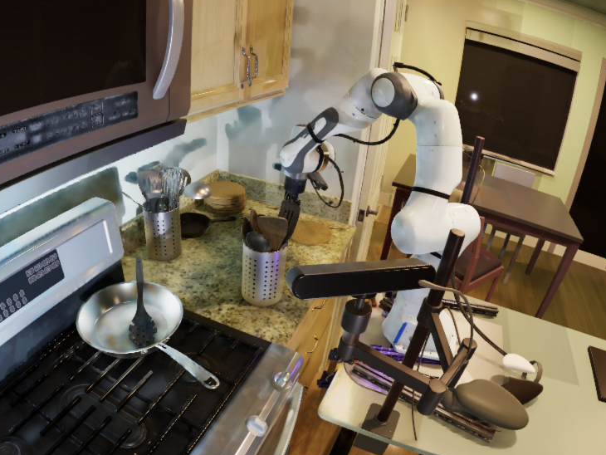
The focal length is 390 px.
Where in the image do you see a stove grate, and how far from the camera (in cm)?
(56, 390), 67.6 cm

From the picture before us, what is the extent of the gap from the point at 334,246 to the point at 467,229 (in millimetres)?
604

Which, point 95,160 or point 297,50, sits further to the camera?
point 297,50

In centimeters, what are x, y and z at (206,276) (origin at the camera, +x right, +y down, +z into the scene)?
(-29.5, 14.9, 116.7)

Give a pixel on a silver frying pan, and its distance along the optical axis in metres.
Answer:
(106, 304), 0.925 metres

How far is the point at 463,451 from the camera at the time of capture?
2.478 ft

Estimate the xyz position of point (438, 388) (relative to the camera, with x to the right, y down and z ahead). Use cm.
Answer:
(15.7, 17.8, 40.1)

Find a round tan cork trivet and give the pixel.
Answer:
(317, 234)

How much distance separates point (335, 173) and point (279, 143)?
25.7cm

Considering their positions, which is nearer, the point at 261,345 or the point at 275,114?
the point at 261,345

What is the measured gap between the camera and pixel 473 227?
0.89m

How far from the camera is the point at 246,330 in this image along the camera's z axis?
3.206 ft

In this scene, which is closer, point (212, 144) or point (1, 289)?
point (1, 289)

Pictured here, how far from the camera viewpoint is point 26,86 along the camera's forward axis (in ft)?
1.26

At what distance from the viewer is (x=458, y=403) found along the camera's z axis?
2.693 feet

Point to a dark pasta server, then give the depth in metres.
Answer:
(139, 330), 0.869 metres

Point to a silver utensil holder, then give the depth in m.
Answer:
[246,284], 1.052 m

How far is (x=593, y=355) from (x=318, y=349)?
1.12 meters

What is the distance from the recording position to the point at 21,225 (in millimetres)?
810

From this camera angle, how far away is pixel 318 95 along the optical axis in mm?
1412

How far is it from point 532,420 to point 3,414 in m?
1.30

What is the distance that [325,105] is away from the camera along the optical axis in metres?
1.42
